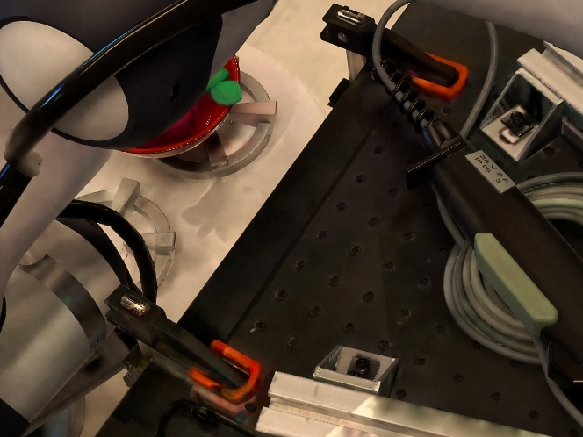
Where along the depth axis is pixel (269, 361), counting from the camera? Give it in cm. 87.1 cm
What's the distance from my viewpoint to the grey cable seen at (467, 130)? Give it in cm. 93.0 cm
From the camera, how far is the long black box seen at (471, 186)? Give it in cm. 86.7 cm
